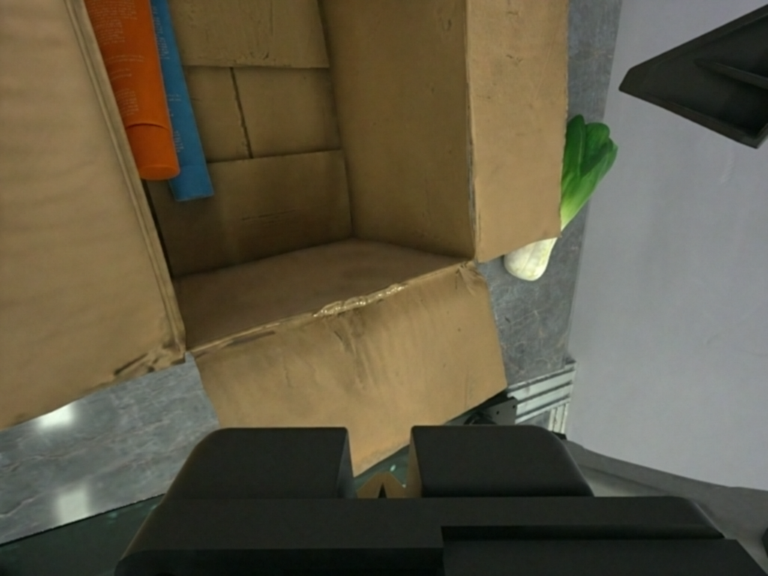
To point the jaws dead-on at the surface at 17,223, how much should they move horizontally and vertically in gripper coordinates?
Move 119 mm to the left and 104 mm up.
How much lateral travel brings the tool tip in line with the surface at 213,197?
Estimate: 141 mm to the left.
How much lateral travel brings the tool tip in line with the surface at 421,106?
Estimate: 28 mm to the right.
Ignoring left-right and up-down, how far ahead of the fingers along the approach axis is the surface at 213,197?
Around 201 mm forward.
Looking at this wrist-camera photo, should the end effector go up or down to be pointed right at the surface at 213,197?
Up, as the camera sees it.
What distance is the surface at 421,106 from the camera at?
Approximately 249 mm.
